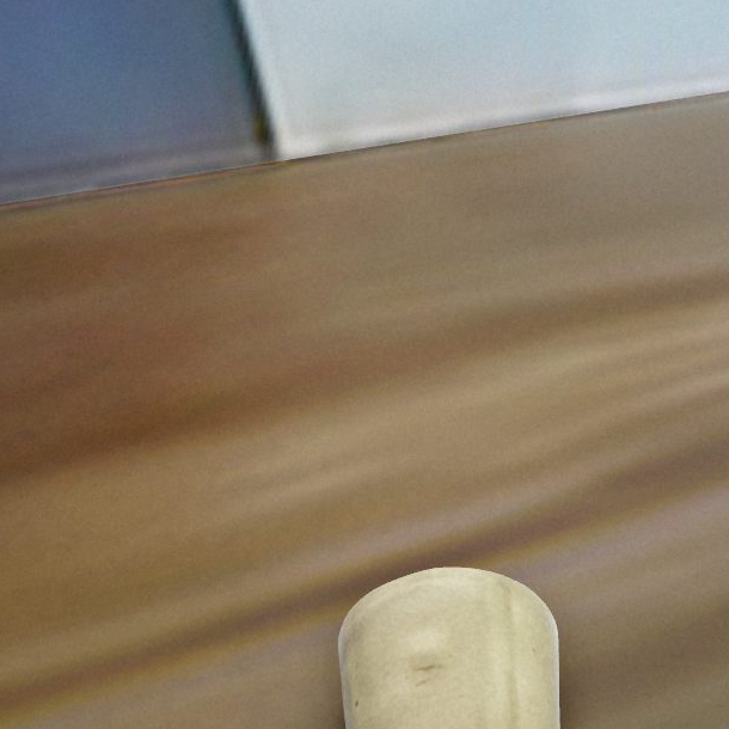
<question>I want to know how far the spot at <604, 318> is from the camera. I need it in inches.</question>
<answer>Close to 8.4 inches.</answer>
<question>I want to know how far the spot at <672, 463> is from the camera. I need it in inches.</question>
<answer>Close to 7.2 inches.</answer>
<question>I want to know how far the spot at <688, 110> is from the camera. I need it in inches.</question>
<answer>Close to 11.1 inches.</answer>
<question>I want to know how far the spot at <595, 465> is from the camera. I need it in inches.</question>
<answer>Close to 7.2 inches.</answer>
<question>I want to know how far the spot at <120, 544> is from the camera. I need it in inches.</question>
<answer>Close to 6.5 inches.</answer>
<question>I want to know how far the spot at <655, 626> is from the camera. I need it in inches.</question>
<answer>Close to 6.2 inches.</answer>
